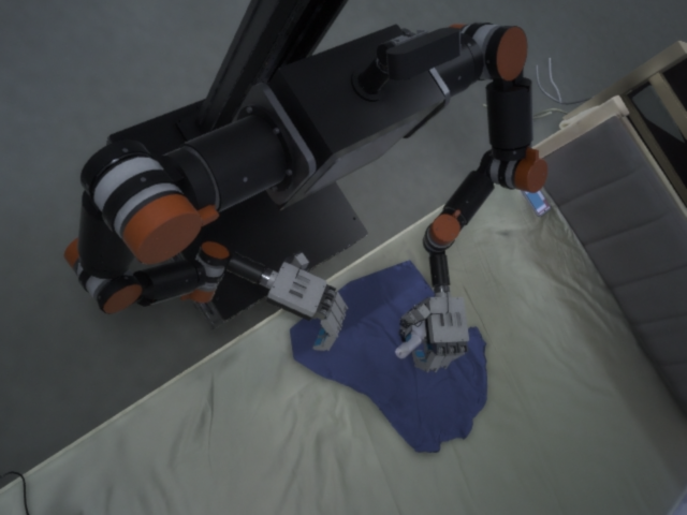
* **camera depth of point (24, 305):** 6ft
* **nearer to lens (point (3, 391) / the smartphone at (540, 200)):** Point (3, 391)
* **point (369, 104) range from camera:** 4ft
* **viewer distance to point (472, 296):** 6ft
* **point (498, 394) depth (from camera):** 6ft
